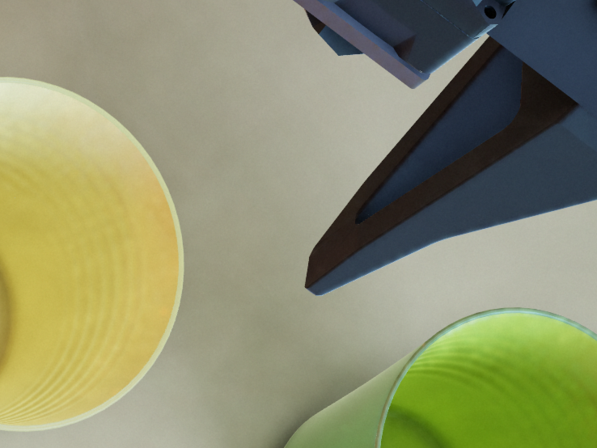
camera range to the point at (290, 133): 78.3 centimetres.
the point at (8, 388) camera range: 71.9 centimetres.
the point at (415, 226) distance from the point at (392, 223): 0.5 centimetres.
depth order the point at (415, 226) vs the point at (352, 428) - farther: The point at (352, 428).
